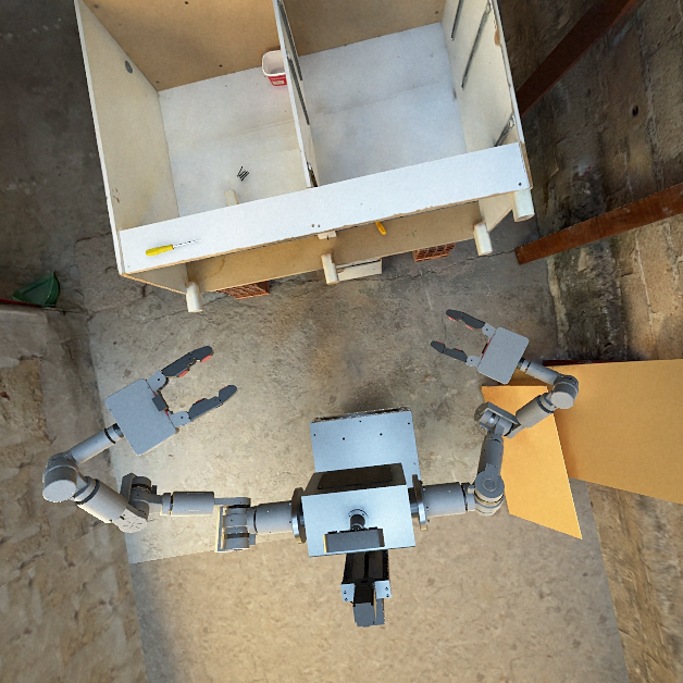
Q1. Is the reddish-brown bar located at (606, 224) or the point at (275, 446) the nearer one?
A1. reddish-brown bar located at (606, 224)

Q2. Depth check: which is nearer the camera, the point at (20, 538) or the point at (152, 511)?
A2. point at (152, 511)

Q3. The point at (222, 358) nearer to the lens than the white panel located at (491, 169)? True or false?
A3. False

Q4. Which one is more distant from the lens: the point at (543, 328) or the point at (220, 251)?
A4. point at (543, 328)

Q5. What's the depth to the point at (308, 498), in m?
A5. 1.18

